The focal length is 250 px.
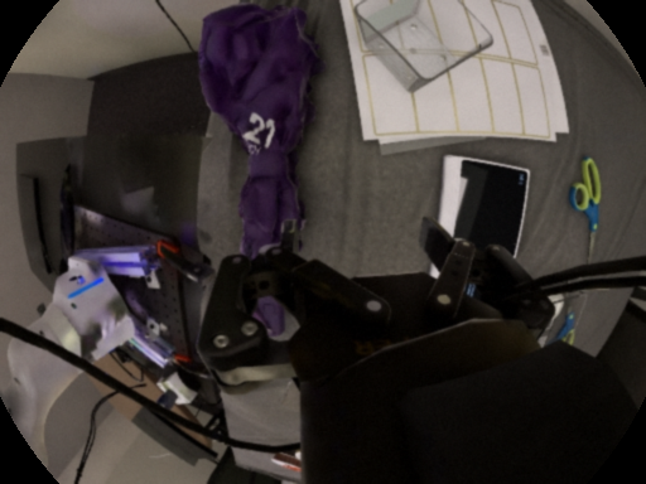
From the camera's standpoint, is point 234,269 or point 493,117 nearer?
point 234,269

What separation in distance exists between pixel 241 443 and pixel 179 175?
344 millimetres

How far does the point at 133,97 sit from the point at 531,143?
173.2 cm

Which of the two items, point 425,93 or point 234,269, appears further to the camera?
point 425,93

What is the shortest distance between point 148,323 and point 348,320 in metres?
0.51

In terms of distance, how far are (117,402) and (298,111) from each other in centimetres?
154.2

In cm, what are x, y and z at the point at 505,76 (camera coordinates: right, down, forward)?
(23.0, -21.0, 20.0)

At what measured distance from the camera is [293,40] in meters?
0.19

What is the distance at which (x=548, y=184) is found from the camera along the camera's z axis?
0.23 meters

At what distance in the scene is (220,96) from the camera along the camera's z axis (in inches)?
8.00

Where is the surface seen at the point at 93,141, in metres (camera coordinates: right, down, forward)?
(-0.458, -0.200, 0.312)

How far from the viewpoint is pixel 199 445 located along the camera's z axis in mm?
659

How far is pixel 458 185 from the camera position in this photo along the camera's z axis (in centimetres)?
24.6

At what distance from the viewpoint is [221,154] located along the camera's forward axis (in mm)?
284

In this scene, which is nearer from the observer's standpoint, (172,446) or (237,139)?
(237,139)

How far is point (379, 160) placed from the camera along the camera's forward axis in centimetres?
26.9

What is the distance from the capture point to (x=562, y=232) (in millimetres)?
249
